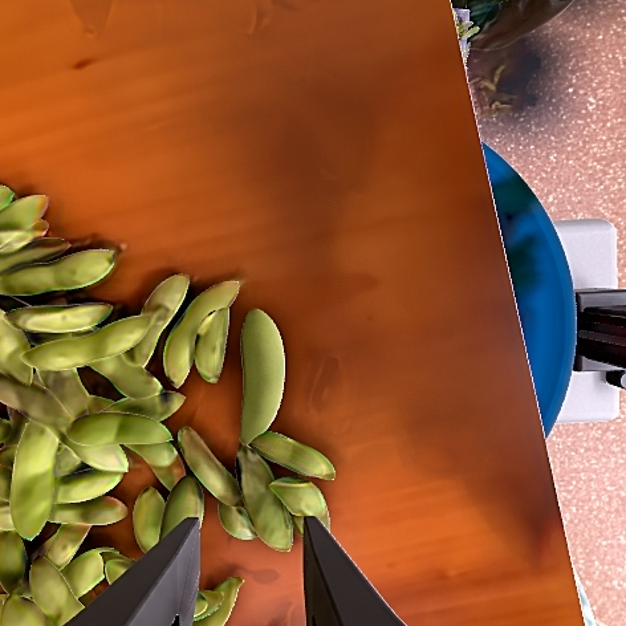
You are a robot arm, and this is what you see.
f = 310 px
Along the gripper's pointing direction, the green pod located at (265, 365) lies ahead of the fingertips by 41 mm.
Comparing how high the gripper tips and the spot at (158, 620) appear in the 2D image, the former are higher.
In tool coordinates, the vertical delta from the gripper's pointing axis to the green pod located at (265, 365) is 27 mm up.
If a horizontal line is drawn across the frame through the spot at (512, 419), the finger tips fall below it.
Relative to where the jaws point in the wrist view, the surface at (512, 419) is 4 mm up.
